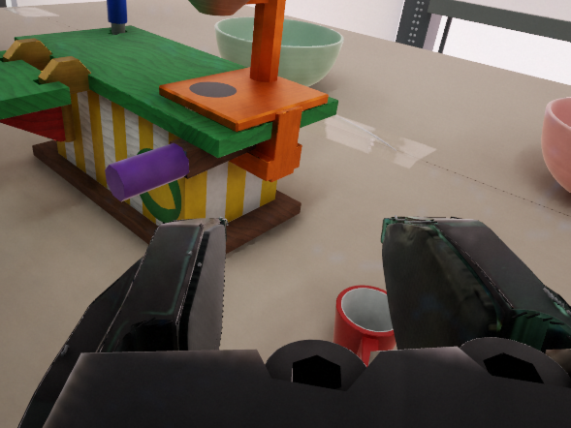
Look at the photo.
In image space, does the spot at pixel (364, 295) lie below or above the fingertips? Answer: below
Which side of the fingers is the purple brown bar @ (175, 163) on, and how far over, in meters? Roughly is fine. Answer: left by 0.04 m
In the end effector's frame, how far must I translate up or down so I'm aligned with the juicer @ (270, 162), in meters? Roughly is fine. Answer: down by 0.02 m
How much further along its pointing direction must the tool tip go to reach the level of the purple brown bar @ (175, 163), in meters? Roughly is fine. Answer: 0.08 m
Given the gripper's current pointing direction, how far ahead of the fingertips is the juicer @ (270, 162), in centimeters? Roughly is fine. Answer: 11 cm
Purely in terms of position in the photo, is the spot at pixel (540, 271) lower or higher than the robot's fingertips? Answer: lower
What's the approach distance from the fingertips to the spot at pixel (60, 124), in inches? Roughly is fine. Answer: 7 in
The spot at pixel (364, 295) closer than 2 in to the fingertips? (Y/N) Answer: N
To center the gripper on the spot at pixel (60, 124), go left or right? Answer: left
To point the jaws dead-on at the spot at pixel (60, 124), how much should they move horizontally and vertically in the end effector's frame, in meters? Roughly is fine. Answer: left by 0.12 m, then down by 0.02 m
